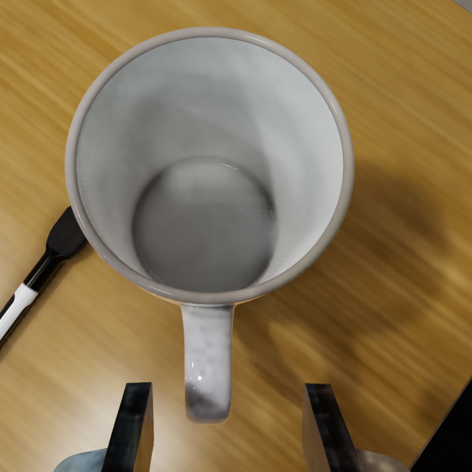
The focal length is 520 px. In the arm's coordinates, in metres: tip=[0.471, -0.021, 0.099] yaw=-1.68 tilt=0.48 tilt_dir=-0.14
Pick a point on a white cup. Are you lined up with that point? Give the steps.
White cup: at (214, 212)
Where the gripper would land: (225, 400)
Offset right in the picture ≈ -0.002 m
Offset up in the picture ≈ 0.082 m
Picture right, in the arm's axes = (cos(yaw), sin(yaw)) = (cos(-1.68), sin(-1.68)) = (-0.109, -0.994)
Picture up, in the arm's axes = (-sin(yaw), cos(yaw)) = (0.994, -0.109)
Move = offset right · picture right + offset up · picture up = -0.002 · (-0.109, -0.994) + 0.082 · (0.994, -0.109) = (0.082, -0.007) m
Goal = tip + move = (0.471, -0.021) + (0.082, -0.007) = (0.553, -0.028) m
Distance to move = √(0.082² + (-0.007)²) = 0.082 m
Lined up (within 0.02 m)? 0.082 ≥ 0.02, so no
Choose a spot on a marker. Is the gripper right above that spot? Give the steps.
Marker: at (4, 325)
Where the gripper would land: (225, 400)
Offset right in the picture ≈ -0.105 m
Offset up in the picture ≈ 0.024 m
Picture right, in the arm's axes = (cos(yaw), sin(yaw)) = (cos(-1.68), sin(-1.68)) = (-0.109, -0.994)
Picture up, in the arm's axes = (-sin(yaw), cos(yaw)) = (0.994, -0.109)
Move = offset right · picture right + offset up · picture up = -0.105 · (-0.109, -0.994) + 0.024 · (0.994, -0.109) = (0.035, 0.102) m
Goal = tip + move = (0.471, -0.021) + (0.035, 0.102) = (0.506, 0.081) m
Distance to move = √(0.035² + 0.102²) = 0.108 m
Lined up (within 0.02 m)? 0.108 ≥ 0.02, so no
